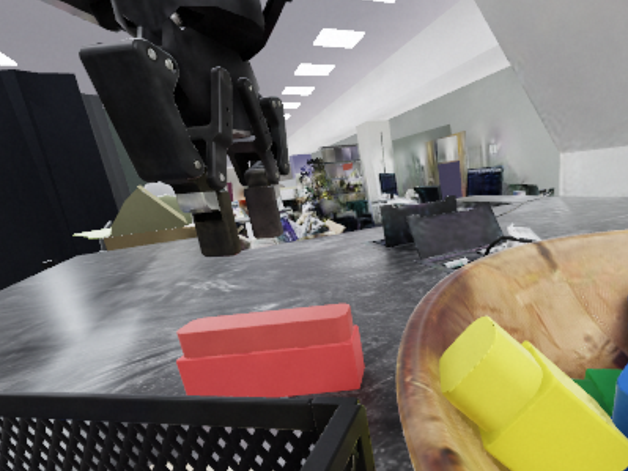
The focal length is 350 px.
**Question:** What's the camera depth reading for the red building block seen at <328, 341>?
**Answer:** 9.9 inches

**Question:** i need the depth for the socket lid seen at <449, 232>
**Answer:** 24.4 inches

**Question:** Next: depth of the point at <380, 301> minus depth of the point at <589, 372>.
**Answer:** 11.2 inches

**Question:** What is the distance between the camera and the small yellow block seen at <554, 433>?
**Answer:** 3.2 inches

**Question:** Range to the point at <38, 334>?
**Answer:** 22.2 inches

